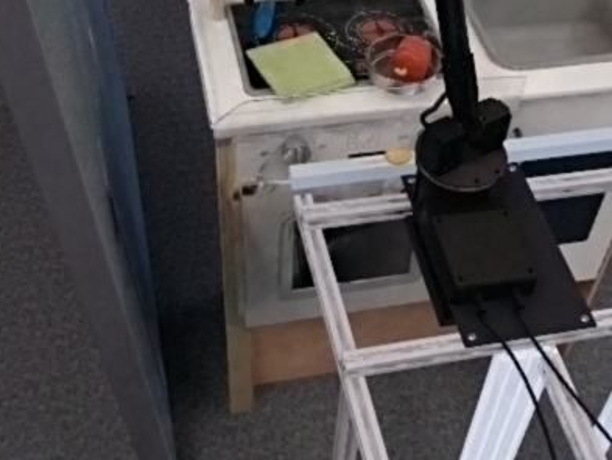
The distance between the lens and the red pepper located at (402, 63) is 1.18 m.
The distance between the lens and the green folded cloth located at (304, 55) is 1.23 m.
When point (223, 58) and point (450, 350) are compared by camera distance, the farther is point (223, 58).
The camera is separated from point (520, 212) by 1.02 m.
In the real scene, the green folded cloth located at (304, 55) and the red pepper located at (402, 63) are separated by 0.13 m, point to point.
